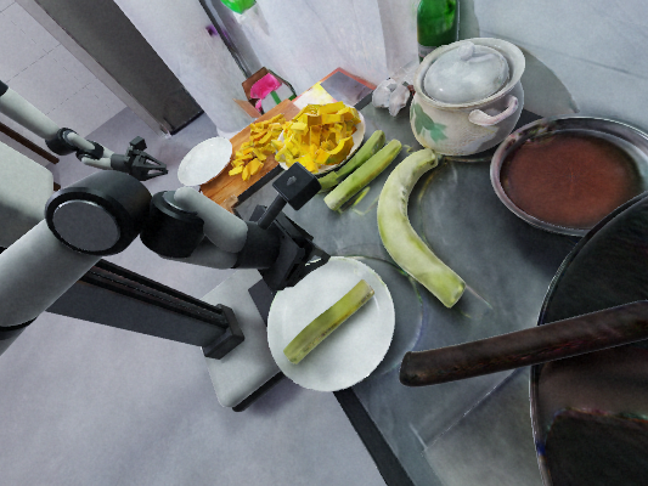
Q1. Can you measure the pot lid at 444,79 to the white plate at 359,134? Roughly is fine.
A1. 20cm.

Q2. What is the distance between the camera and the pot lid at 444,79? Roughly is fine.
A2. 45cm.

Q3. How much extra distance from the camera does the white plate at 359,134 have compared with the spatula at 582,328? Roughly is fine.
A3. 43cm.

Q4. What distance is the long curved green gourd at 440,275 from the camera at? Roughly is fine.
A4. 40cm.

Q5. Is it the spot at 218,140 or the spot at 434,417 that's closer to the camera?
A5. The spot at 434,417.

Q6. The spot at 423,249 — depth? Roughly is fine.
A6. 43cm.

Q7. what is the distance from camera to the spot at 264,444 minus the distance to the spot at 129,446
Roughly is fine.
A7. -18cm.

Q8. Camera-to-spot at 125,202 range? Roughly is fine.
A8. 25cm.

